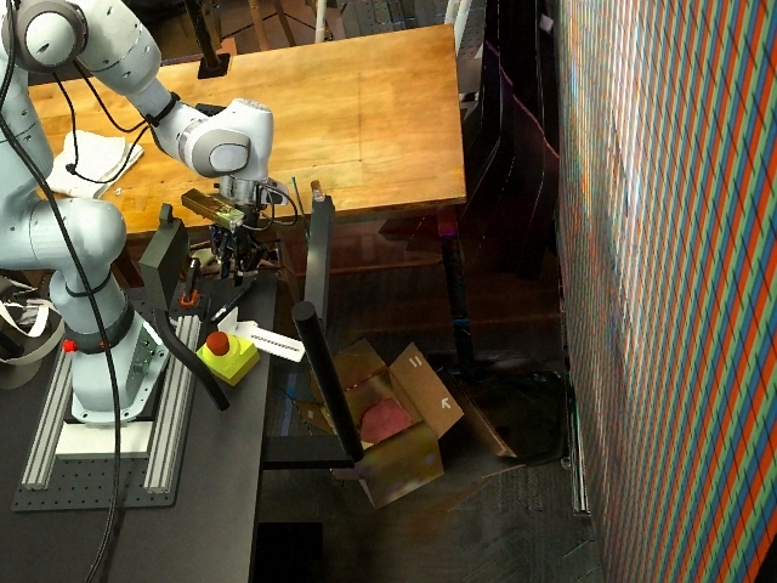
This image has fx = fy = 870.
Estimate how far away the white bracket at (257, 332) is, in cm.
172.0
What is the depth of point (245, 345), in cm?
158.4
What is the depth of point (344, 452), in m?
1.49
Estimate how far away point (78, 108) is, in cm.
223.0
